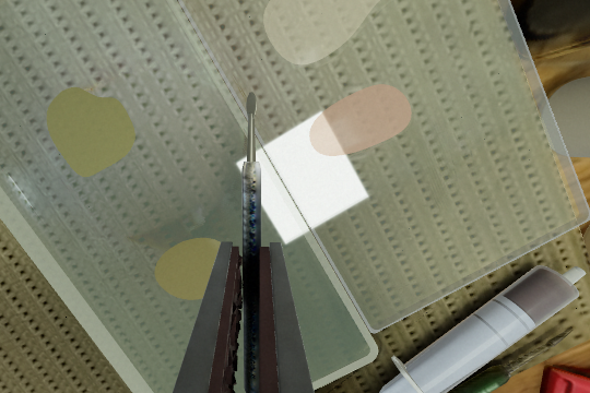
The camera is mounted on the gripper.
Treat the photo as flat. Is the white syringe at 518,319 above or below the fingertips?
Below
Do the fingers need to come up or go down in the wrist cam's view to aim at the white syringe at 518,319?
Down
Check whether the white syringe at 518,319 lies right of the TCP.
Yes
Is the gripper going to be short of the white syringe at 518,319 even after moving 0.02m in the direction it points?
No
